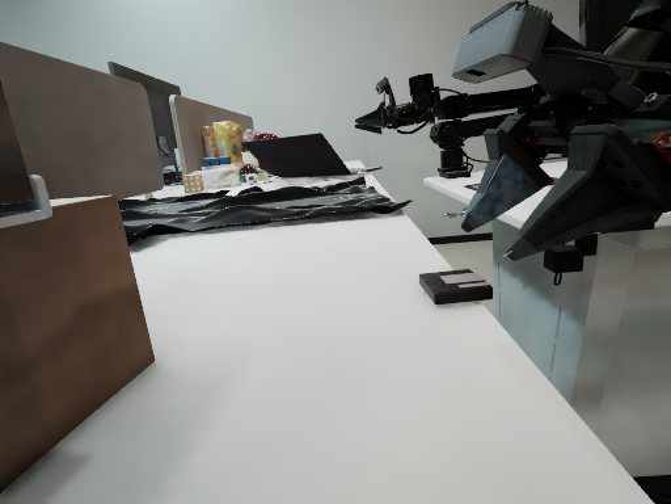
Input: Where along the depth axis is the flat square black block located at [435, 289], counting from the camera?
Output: About 24.7 cm.
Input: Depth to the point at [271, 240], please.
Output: About 47.0 cm.
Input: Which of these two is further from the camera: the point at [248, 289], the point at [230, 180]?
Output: The point at [230, 180].
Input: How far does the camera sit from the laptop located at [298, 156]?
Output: About 131.8 cm.
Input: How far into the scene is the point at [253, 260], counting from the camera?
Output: About 39.0 cm.
